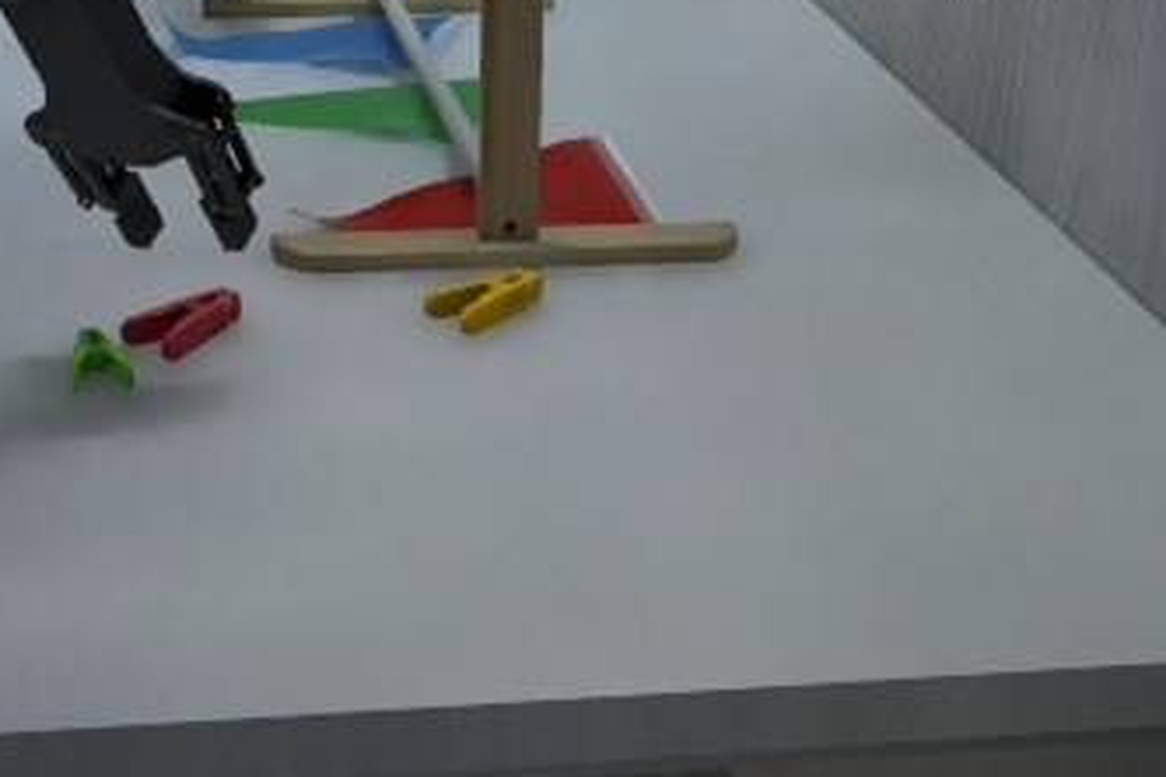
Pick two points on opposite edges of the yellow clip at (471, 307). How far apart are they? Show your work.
Actual size ≈ 5.3 cm
Endpoints: (431, 317), (542, 290)
Size in pixels = sqrt((542 - 431)^2 + (317 - 290)^2) = 114 px
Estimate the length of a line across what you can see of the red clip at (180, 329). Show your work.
Actual size ≈ 5.4 cm
Endpoints: (130, 346), (241, 309)
Size in pixels = sqrt((241 - 130)^2 + (346 - 309)^2) = 117 px
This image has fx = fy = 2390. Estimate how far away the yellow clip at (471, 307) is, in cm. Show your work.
Depth = focal length * actual size / size in pixels = 2390 * 5.3 / 114 = 111.1 cm
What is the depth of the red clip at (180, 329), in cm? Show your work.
Depth = focal length * actual size / size in pixels = 2390 * 5.4 / 117 = 110.3 cm
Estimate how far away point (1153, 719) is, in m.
0.82
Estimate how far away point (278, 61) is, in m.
1.42
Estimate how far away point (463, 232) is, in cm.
114.3
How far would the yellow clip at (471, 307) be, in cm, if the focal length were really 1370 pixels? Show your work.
Depth = focal length * actual size / size in pixels = 1370 * 5.3 / 114 = 63.7 cm
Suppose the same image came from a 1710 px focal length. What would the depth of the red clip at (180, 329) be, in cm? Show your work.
Depth = focal length * actual size / size in pixels = 1710 * 5.4 / 117 = 78.9 cm
